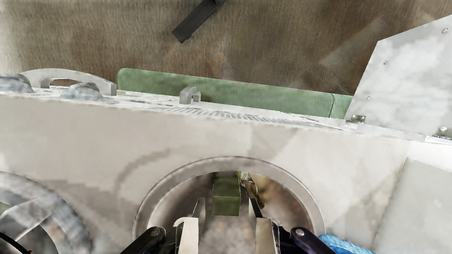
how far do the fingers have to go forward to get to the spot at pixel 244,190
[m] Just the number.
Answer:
0.037
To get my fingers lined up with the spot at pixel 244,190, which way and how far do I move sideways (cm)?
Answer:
right: 2.2
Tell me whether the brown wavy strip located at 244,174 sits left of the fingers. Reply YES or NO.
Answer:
NO
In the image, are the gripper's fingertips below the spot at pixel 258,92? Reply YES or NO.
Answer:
YES
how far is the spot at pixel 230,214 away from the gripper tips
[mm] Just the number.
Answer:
18
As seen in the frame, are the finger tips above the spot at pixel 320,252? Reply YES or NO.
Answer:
YES
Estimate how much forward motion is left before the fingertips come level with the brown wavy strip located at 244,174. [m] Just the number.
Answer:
0.009
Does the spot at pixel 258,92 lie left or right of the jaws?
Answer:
right
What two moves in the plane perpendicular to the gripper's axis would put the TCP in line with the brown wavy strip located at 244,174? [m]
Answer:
right: 0.019 / up: 0.029
